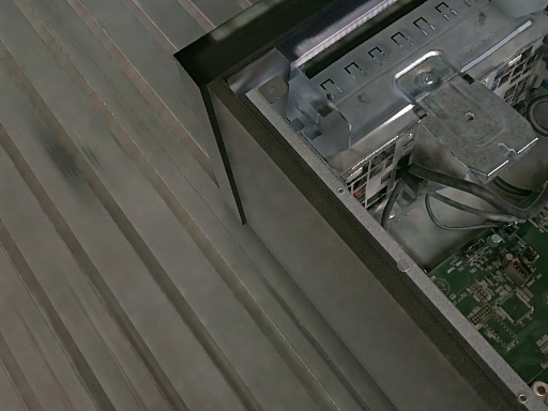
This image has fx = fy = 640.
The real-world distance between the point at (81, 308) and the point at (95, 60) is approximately 0.226 metres.
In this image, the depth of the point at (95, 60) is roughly 0.560 metres.
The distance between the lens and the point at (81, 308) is 0.461 metres.
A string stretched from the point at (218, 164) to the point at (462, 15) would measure 0.185 metres.
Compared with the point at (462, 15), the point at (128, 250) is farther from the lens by 0.066 metres.
